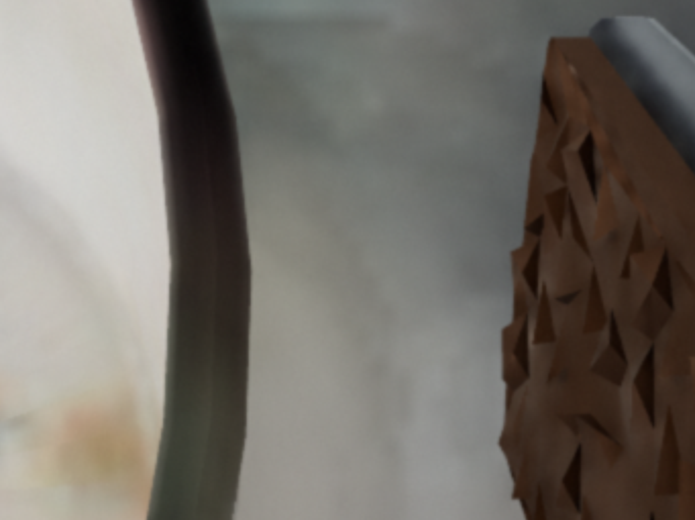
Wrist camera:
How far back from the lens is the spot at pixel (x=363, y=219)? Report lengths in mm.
168 mm
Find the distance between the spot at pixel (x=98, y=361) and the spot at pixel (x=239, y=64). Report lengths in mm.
38 mm
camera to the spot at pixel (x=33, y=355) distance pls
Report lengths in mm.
166 mm
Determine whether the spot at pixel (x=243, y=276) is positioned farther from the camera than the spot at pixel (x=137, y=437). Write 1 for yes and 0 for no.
0
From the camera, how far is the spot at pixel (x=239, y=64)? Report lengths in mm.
175 mm
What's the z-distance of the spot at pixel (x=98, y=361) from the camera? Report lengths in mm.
165 mm
